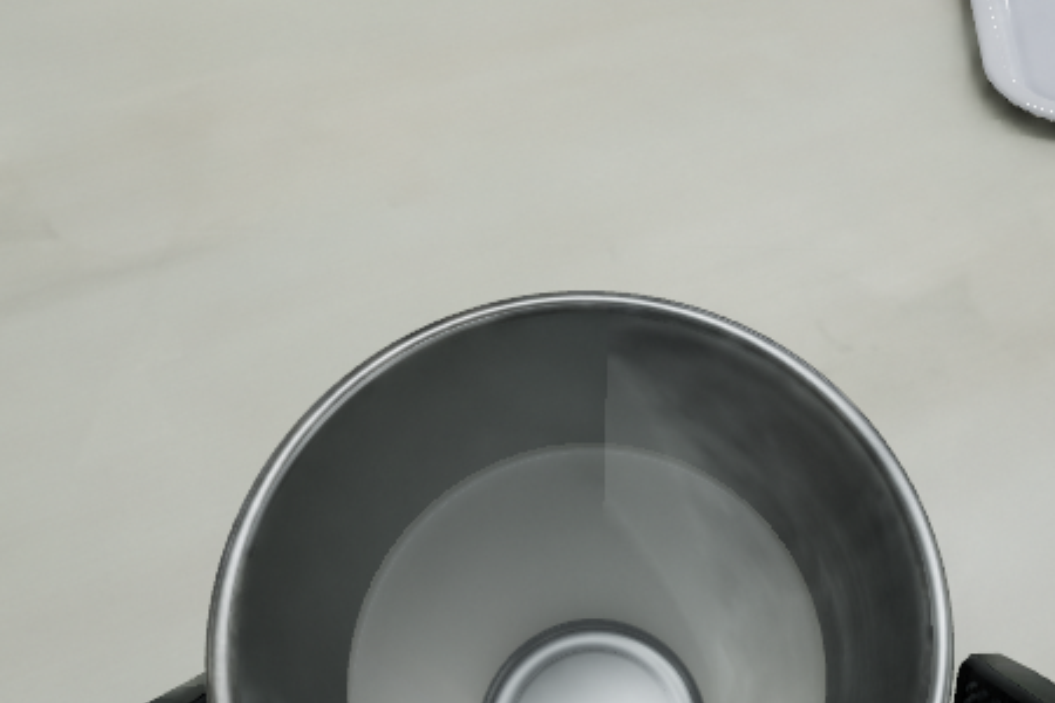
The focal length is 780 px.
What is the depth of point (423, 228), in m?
0.285
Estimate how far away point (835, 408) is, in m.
0.106
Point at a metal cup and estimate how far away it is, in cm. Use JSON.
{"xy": [477, 561], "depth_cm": 13.2}
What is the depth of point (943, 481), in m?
0.242
